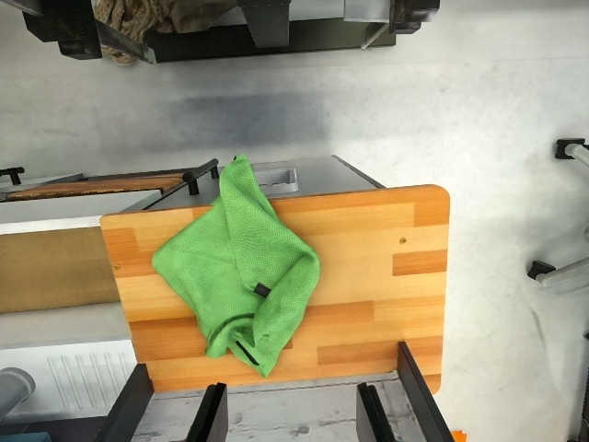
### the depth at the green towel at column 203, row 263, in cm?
37.7

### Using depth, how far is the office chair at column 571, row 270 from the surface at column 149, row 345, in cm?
110.6

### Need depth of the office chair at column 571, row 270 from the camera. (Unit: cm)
92.8

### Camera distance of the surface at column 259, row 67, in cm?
84.4

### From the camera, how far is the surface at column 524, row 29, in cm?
83.2

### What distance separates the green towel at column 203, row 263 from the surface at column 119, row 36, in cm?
24.9

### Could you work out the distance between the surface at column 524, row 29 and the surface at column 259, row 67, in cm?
68.5

